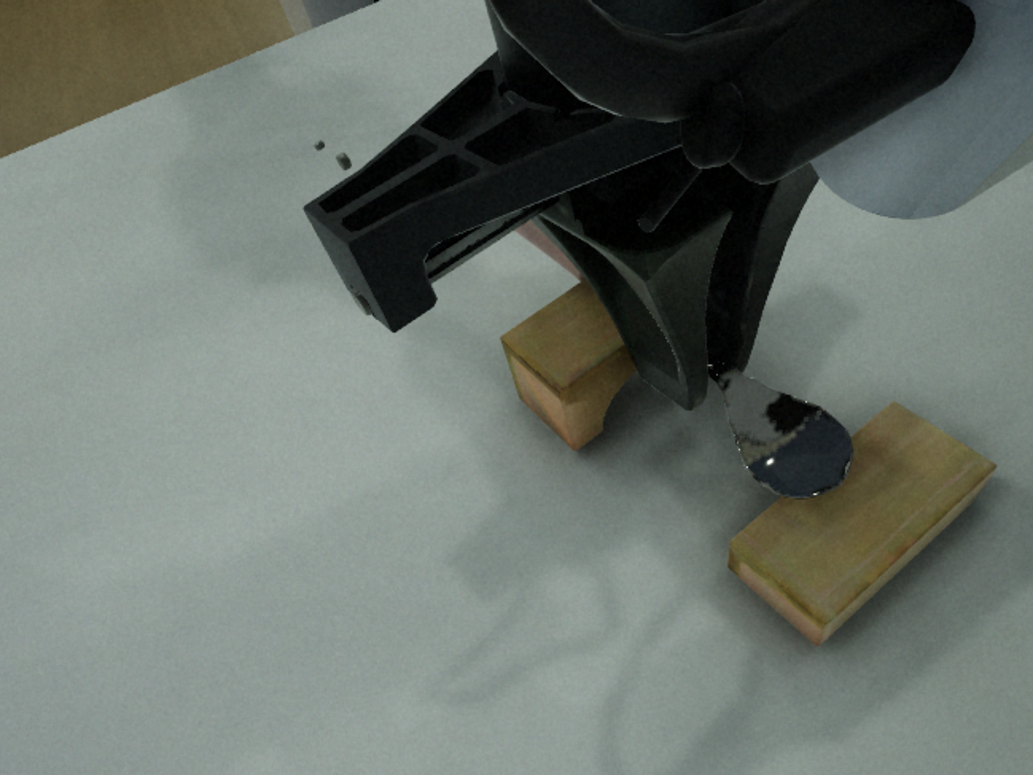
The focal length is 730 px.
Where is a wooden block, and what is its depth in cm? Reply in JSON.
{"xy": [814, 543], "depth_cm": 17.2}
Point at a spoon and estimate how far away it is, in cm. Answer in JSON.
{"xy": [782, 459], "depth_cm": 18.4}
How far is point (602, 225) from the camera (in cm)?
14.0
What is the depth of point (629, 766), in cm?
16.7
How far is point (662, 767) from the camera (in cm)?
16.6
